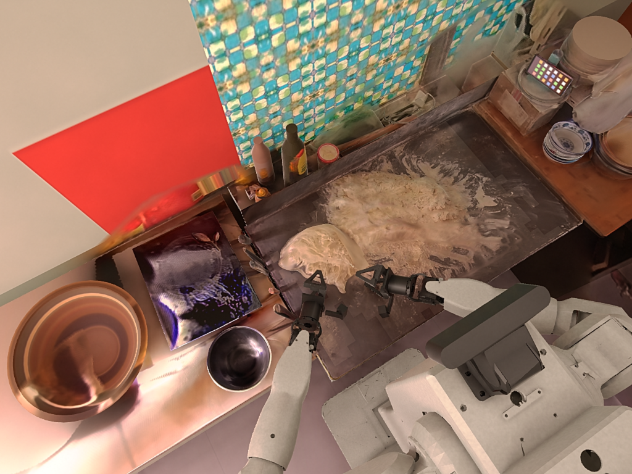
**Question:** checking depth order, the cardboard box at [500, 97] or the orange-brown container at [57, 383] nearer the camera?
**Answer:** the orange-brown container

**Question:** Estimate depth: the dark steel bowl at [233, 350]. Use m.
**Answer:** about 1.33 m

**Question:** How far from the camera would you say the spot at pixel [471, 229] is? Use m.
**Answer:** about 1.47 m

